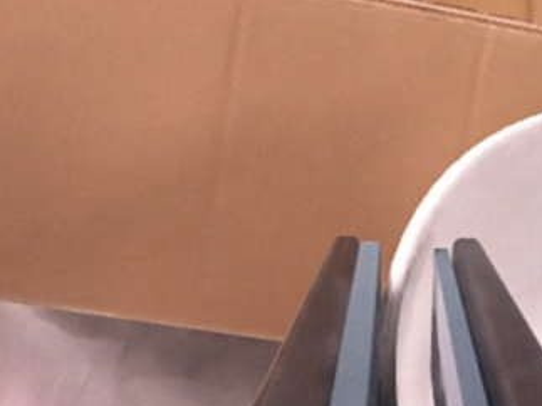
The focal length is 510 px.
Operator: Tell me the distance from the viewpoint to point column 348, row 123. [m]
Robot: 0.208
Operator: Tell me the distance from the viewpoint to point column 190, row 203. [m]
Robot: 0.221
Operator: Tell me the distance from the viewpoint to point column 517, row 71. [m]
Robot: 0.194
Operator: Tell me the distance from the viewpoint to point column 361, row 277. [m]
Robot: 0.062
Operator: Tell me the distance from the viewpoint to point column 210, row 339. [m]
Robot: 0.815
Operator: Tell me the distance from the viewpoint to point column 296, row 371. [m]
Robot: 0.044
